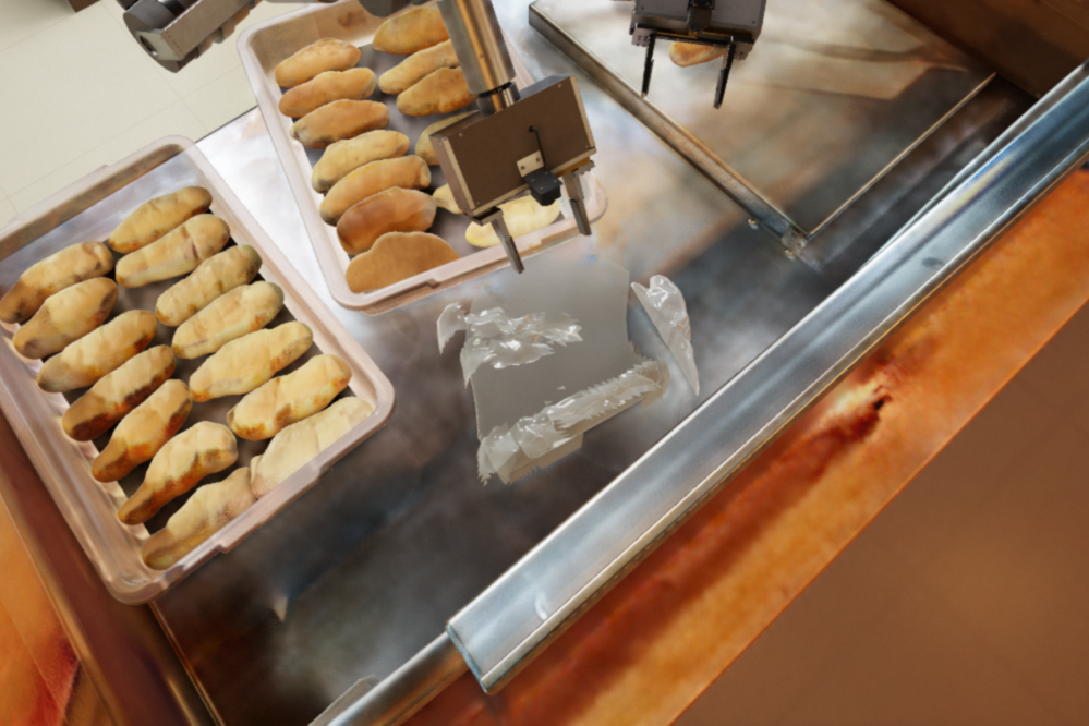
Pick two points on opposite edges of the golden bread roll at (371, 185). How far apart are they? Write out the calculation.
Actual size ≈ 15.5 cm
Endpoints: (319, 208), (425, 163)
Apparent size = sqrt((425 - 319)^2 + (208 - 163)^2) = 115 px
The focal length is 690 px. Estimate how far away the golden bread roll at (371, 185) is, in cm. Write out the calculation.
Distance from the camera = focal length * actual size / apparent size = 690 * 15.5 / 115 = 93.0 cm
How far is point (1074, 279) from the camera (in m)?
0.718
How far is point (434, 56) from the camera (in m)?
1.012
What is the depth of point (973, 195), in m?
0.500
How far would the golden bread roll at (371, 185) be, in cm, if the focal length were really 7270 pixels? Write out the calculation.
Distance from the camera = focal length * actual size / apparent size = 7270 * 15.5 / 115 = 979.9 cm
